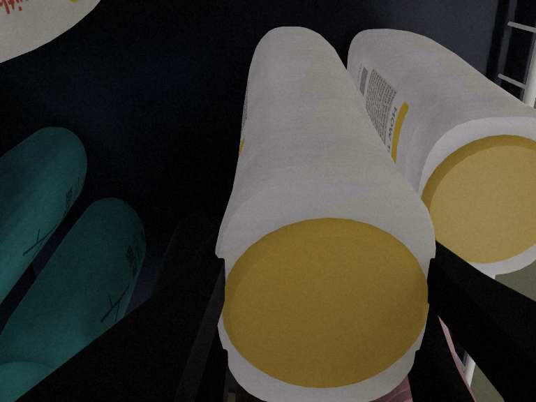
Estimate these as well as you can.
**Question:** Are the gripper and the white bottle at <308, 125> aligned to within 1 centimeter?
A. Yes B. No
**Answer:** B. No

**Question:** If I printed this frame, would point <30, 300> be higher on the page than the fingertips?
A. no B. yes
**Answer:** A. no

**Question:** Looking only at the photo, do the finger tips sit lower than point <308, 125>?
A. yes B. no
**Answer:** A. yes

